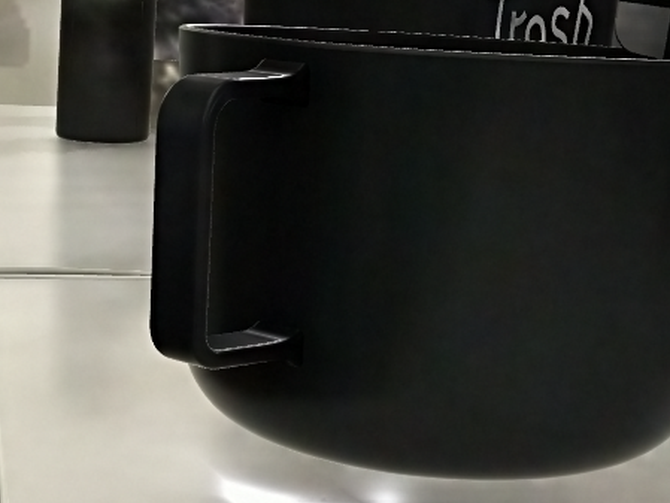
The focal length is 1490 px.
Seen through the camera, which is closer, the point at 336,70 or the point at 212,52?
the point at 336,70

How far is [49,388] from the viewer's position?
0.441 m

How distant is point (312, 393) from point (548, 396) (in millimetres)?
46

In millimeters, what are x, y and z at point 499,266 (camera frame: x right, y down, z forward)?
(31, 3, 279)

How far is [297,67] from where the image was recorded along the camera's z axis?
279 millimetres

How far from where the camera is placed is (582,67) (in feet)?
0.894

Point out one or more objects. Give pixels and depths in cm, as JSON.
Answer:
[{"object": "black cup", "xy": [303, 239], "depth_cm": 28.7}]

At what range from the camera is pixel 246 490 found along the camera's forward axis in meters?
0.364

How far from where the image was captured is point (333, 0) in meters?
0.617

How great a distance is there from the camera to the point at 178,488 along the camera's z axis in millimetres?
361

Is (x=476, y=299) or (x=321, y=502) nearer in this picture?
(x=476, y=299)

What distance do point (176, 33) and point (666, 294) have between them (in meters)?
1.168

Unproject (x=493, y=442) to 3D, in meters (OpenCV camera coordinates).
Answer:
(0.030, 0.037, 0.289)

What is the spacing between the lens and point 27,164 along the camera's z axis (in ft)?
3.301

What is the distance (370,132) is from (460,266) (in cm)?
3.0

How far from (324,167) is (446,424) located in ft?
0.179

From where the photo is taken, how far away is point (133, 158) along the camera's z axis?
1080mm

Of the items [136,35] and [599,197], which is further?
[136,35]
